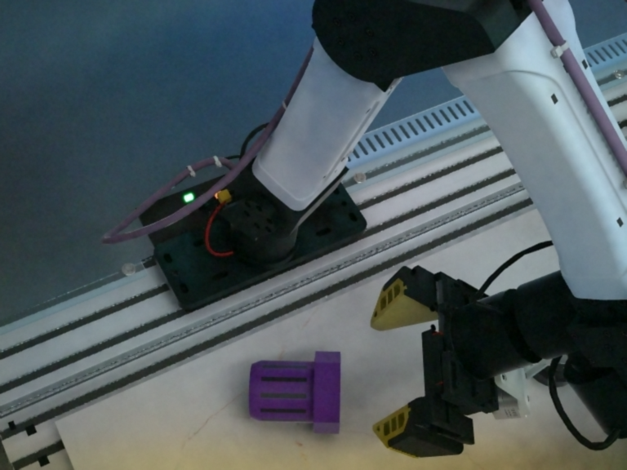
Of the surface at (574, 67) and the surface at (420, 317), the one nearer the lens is the surface at (574, 67).
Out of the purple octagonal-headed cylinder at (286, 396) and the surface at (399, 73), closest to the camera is the surface at (399, 73).
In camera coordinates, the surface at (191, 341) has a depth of 85.1 centimetres.
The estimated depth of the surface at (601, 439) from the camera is 83.2 centimetres.
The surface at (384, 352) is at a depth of 85.3 centimetres.
